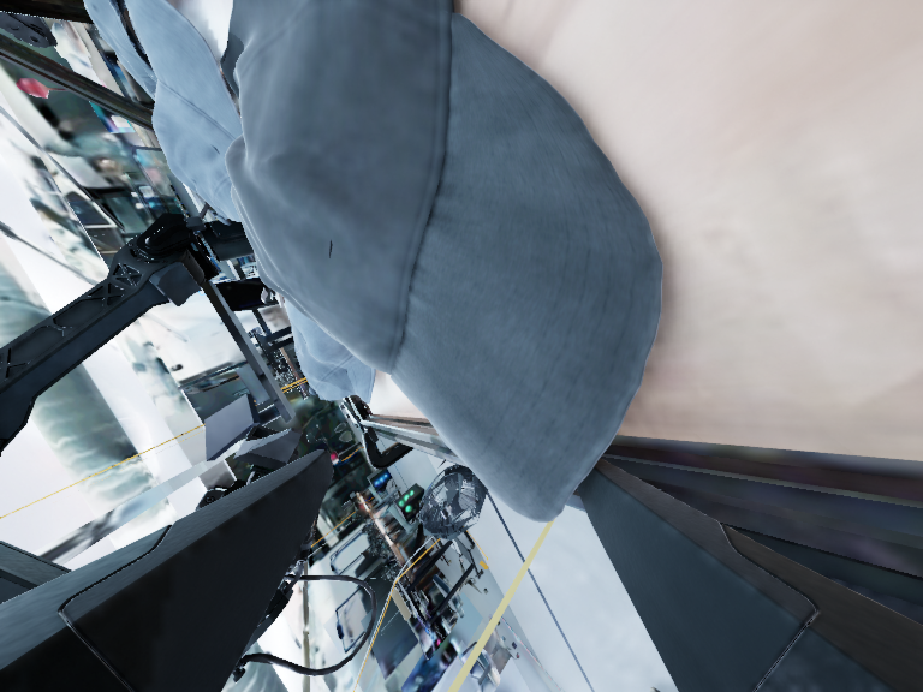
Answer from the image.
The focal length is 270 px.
How far off is point 307,126 from whoever took this picture, in cm? Tell me briefly.
Answer: About 7.2 cm.
In the tool frame, what's the up/down move from the current aim to point 376,94, in cm? Tell me briefly.
Answer: Approximately 10.3 cm up.
how far forward must the claw go to be level with point 358,387
(Unit: cm) Tell me briefly.
Answer: Around 18.7 cm to go.
Which way should you move, and how far in each direction, so you point directly at point 307,126, in cm? Tell me briefly.
Answer: Shift 3.9 cm left and 9.5 cm up.
Point 376,94, relative to the gripper: left side or right side? Tell me briefly.
Answer: Left, no doubt.
Point 376,94: how far in front of the fingers, along the direction the hand points, in cm? Tell me briefly.
Answer: 2.2 cm ahead.
The gripper needs to line up with point 358,387; what side-to-side move does that take, in cm? Tell me briefly.
Answer: Roughly 10.9 cm left for point 358,387.
